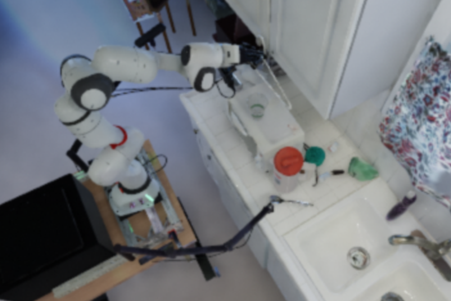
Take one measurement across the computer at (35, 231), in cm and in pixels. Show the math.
Real size ≈ 39.7 cm
Opposite edges: (19, 195), (60, 285)
Size in pixels = √((60 − 19)² + (285 − 195)²) = 99 px
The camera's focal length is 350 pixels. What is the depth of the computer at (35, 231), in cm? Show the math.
Depth = focal length × real size ÷ size in pixels = 350 × 39.7 ÷ 99 = 140.4 cm
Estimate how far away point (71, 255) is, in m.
1.297
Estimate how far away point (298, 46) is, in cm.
115.8
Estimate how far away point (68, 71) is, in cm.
102.8
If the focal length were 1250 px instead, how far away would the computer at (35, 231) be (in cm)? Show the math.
Depth = focal length × real size ÷ size in pixels = 1250 × 39.7 ÷ 99 = 501.3 cm
